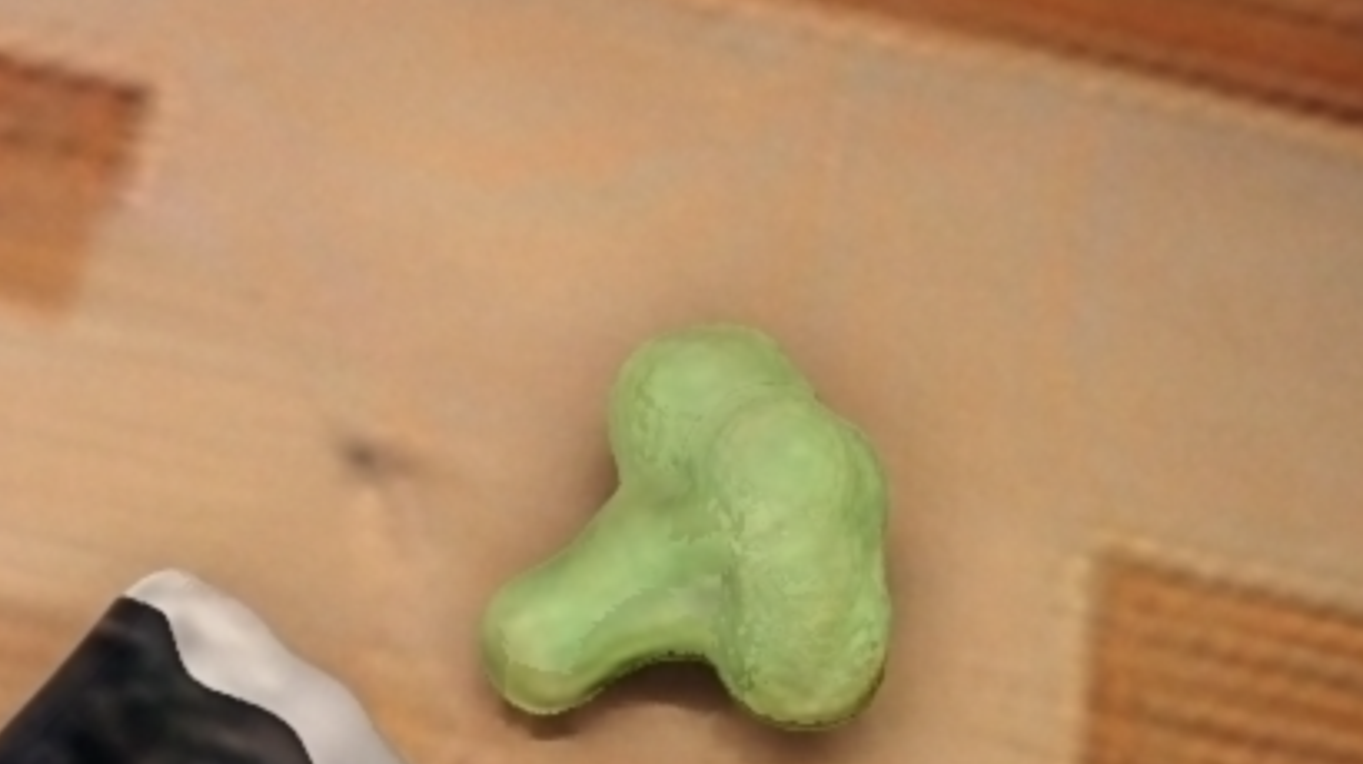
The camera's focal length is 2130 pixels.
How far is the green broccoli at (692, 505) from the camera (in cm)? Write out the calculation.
Physical size ≈ 3.2 cm
Opposite edges: (683, 660), (704, 326)
Apparent size = √((704 - 683)² + (660 - 326)²) = 335 px
Depth = focal length · physical size / apparent size = 2130 · 3.2 / 335 = 20.3 cm
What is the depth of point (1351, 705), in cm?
21.8
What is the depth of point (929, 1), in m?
0.245
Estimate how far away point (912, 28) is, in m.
0.243
